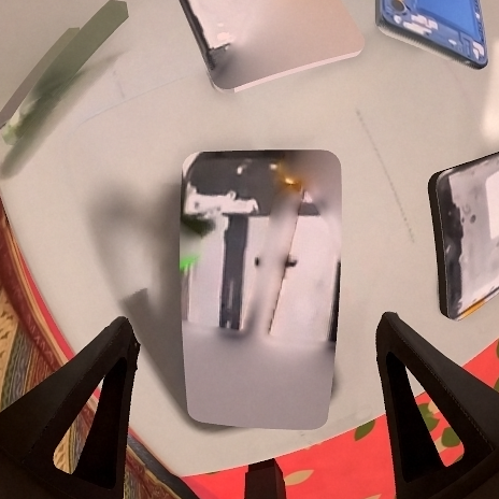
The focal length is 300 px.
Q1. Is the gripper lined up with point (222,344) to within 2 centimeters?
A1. No

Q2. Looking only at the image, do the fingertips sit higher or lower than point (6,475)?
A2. Higher

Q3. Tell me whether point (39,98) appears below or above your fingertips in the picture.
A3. Above

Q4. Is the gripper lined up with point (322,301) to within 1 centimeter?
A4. No

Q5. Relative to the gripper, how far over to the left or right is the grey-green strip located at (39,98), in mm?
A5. Left 114 millimeters

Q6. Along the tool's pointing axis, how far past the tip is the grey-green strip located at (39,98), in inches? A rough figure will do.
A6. ~3 inches

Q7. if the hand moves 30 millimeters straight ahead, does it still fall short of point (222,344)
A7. No

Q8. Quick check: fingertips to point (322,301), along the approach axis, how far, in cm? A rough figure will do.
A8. ~3 centimeters

